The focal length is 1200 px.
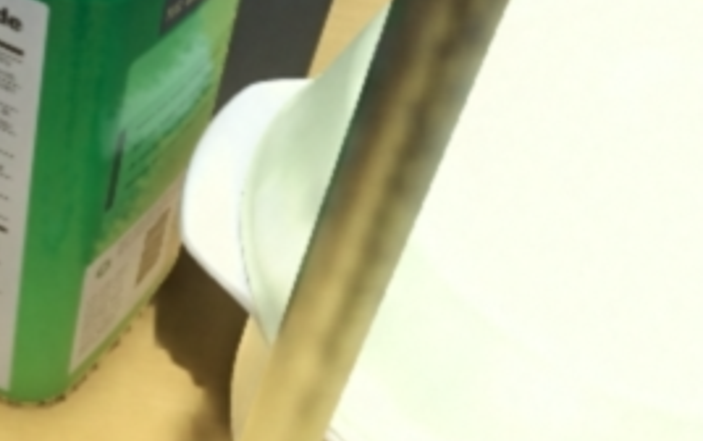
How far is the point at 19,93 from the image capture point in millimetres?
281

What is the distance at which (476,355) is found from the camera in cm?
26.0

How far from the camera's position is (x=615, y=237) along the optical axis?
0.871 ft

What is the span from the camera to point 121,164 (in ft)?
1.02

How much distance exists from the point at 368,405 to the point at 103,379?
13.0 centimetres

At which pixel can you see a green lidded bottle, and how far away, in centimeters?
(17, 266), 32.0 centimeters

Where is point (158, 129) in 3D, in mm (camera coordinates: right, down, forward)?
(-50, -24, 321)

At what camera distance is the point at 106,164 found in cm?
30.2

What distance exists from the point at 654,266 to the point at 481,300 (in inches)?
1.59

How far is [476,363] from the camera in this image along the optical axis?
26.1 cm

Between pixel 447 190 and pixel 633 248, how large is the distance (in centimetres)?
4.4

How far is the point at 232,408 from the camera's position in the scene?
1.217 ft

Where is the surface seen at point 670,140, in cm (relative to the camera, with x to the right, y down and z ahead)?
(7.9, -2.0, 29.1)

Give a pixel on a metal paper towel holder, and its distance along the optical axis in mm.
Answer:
(413,111), 104 mm

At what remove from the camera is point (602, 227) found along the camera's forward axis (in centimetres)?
26.7
